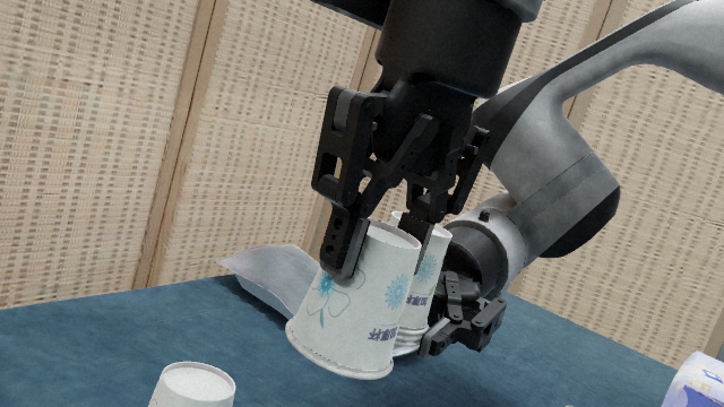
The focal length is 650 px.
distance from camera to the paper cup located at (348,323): 38.0 centimeters
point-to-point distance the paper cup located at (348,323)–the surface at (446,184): 10.3 centimeters
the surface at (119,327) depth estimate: 67.2 centimeters
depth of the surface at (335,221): 36.8 centimeters
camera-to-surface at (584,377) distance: 97.3 centimeters
